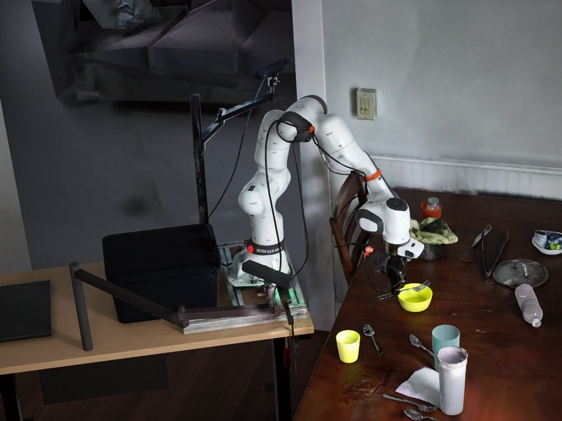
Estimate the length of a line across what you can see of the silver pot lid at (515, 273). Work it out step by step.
Real size ~ 19.6 cm
Opposite edges: (492, 274), (548, 272)
Apparent size = sqrt((548 - 492)**2 + (274 - 272)**2) = 56 px
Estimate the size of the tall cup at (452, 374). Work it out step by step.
Real size ~ 21.4 cm
Opposite edges: (452, 346), (452, 415)
Apparent size = 415 - 346 = 69 px
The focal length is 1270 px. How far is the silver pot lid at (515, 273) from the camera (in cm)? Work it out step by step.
Distance from the camera = focal length * real size / apparent size = 1270 * 19.6 / 56 = 444.5 cm
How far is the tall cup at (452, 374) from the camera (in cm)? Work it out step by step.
Distance from the camera = focal length * real size / apparent size = 1270 * 21.4 / 69 = 393.9 cm
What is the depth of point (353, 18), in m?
4.794
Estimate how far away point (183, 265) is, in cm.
424.9
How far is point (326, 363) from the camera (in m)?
4.108
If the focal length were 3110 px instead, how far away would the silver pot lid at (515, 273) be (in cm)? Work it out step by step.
Distance from the camera = focal length * real size / apparent size = 3110 * 19.6 / 56 = 1088.5 cm
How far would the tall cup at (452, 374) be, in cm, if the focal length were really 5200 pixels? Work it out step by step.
Distance from the camera = focal length * real size / apparent size = 5200 * 21.4 / 69 = 1612.8 cm
